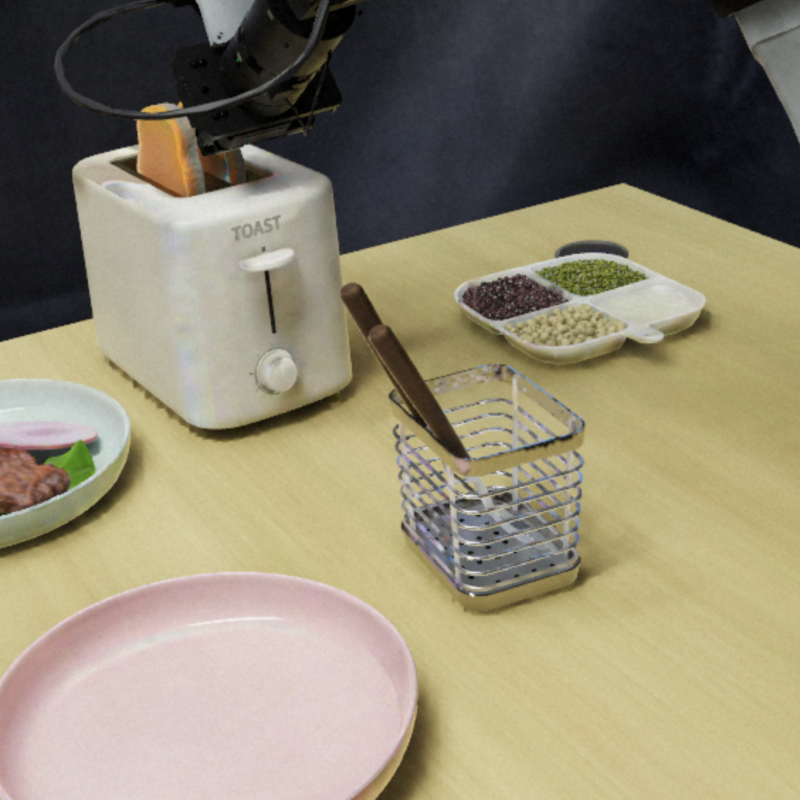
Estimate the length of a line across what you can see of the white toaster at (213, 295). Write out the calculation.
Actual size ≈ 16.1 cm
Edge pixels: (203, 194), (228, 428)
Apparent size = √((228 − 203)² + (428 − 194)²) = 235 px
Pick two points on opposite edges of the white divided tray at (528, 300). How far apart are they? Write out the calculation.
Actual size ≈ 16.3 cm
Edge pixels: (486, 329), (679, 283)
Apparent size = √((679 − 486)² + (329 − 283)²) = 198 px
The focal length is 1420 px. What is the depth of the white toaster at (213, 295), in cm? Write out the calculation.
Distance from the camera = focal length × actual size ÷ apparent size = 1420 × 16.1 ÷ 235 = 97.3 cm
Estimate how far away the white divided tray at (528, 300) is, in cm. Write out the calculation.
Distance from the camera = focal length × actual size ÷ apparent size = 1420 × 16.3 ÷ 198 = 116.9 cm
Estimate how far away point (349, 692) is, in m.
0.71
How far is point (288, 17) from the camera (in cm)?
83.7
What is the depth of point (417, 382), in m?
0.73
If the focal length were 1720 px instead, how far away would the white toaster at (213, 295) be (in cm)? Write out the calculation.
Distance from the camera = focal length × actual size ÷ apparent size = 1720 × 16.1 ÷ 235 = 117.8 cm
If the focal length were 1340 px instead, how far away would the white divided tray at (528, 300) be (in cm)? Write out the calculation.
Distance from the camera = focal length × actual size ÷ apparent size = 1340 × 16.3 ÷ 198 = 110.3 cm
